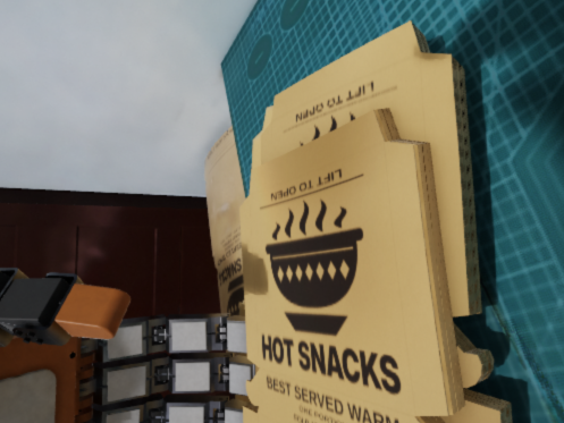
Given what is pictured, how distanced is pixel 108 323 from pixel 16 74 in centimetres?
44.6

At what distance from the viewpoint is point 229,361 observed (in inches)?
15.78

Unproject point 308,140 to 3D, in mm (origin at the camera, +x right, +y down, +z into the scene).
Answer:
(20, -56, 327)

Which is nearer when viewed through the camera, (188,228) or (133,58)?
(133,58)

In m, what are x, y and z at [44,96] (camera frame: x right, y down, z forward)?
(-0.327, -0.159, 0.572)

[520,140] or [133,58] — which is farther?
[133,58]

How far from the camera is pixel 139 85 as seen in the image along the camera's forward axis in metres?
0.59

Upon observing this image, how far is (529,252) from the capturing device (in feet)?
0.75

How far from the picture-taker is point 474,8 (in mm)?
257

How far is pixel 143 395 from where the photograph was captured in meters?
0.40

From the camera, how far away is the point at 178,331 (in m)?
0.40

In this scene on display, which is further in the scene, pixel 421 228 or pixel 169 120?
pixel 169 120

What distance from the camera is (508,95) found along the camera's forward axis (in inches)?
9.40

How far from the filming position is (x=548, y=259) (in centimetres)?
22.1

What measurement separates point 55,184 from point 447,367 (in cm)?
77.3

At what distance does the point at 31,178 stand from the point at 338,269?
0.68 meters

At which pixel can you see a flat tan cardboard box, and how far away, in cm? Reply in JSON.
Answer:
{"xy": [328, 399], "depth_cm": 27.9}

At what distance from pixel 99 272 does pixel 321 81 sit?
0.77 meters
